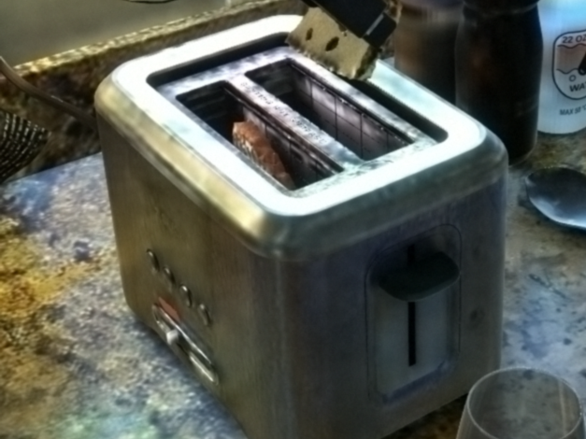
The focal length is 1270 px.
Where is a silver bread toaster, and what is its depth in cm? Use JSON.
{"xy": [272, 304], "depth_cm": 72.2}
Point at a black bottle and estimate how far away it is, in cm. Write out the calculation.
Position in the image: (513, 77)
Edge pixels: (455, 63), (541, 64)
Size in the image = sqrt((541 - 455)^2 + (64 - 63)^2) = 86 px
True size ≈ 7.3 cm
Depth = focal length * true size / size in the image = 1270 * 7.3 / 86 = 107.8 cm
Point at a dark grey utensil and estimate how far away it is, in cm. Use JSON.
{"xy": [582, 208], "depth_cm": 105.0}
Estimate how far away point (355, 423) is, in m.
0.780
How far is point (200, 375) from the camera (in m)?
0.846
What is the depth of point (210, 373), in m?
0.825
